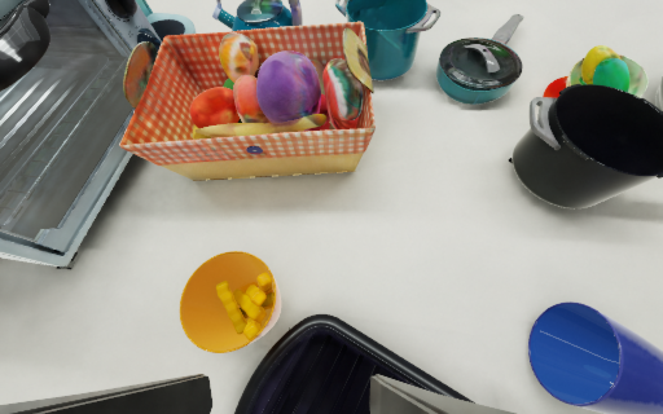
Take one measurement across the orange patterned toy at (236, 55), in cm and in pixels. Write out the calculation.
Actual size ≈ 4.8 cm
Edge pixels: (220, 62), (257, 48)
Size in pixels = √((257 − 220)² + (62 − 48)²) = 40 px
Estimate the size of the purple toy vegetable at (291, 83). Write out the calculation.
Actual size ≈ 7.1 cm
Edge pixels: (256, 93), (318, 77)
Size in pixels = √((318 − 256)² + (93 − 77)²) = 64 px
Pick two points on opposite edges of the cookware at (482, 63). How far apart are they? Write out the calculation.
Actual size ≈ 11.3 cm
Edge pixels: (439, 56), (521, 70)
Size in pixels = √((521 − 439)² + (70 − 56)²) = 83 px
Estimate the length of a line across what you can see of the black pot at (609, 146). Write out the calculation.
Actual size ≈ 12.9 cm
Edge pixels: (587, 84), (587, 206)
Size in pixels = 206 − 84 = 122 px
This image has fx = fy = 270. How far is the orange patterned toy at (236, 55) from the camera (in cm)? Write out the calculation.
Depth = focal length × actual size ÷ size in pixels = 270 × 4.8 ÷ 40 = 32.4 cm
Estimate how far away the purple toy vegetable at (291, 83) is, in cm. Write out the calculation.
Depth = focal length × actual size ÷ size in pixels = 270 × 7.1 ÷ 64 = 30.0 cm
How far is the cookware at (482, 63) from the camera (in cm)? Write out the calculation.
Depth = focal length × actual size ÷ size in pixels = 270 × 11.3 ÷ 83 = 36.8 cm
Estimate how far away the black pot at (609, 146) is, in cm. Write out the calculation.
Depth = focal length × actual size ÷ size in pixels = 270 × 12.9 ÷ 122 = 28.5 cm
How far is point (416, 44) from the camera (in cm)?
39.6
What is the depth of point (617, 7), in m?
0.472
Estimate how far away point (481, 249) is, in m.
0.300
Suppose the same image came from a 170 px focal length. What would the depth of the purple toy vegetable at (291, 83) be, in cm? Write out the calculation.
Depth = focal length × actual size ÷ size in pixels = 170 × 7.1 ÷ 64 = 18.9 cm
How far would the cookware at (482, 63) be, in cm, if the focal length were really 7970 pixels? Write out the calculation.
Depth = focal length × actual size ÷ size in pixels = 7970 × 11.3 ÷ 83 = 1085.1 cm
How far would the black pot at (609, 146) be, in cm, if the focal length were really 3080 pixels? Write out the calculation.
Depth = focal length × actual size ÷ size in pixels = 3080 × 12.9 ÷ 122 = 325.7 cm
